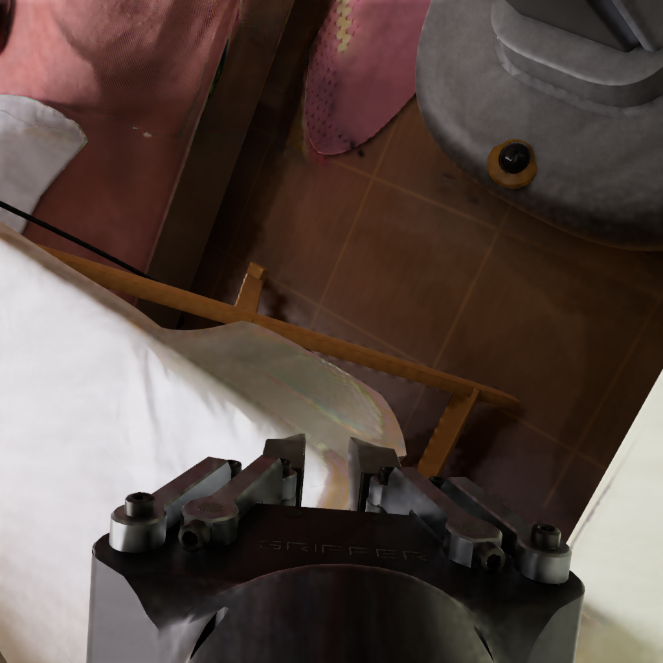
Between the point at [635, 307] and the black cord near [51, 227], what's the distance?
35.0in
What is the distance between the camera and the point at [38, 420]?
21.3in
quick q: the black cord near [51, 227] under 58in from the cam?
yes
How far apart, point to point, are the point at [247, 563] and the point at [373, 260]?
45.9in
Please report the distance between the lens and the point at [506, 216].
43.9in
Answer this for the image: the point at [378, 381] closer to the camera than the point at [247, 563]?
no
